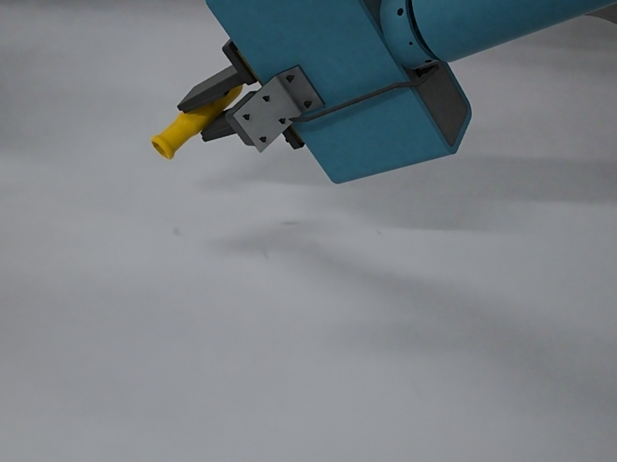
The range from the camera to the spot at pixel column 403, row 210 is 56.9 centimetres.
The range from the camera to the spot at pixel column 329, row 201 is 56.4 centimetres.
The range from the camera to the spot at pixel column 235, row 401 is 41.3 centimetres.
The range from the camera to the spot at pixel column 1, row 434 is 37.6 centimetres.
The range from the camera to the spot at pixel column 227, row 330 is 45.1 centimetres.
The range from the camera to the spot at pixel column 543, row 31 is 86.8 centimetres.
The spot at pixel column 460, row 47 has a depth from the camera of 34.7 centimetres.
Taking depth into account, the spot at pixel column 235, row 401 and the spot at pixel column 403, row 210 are 22.6 centimetres apart.
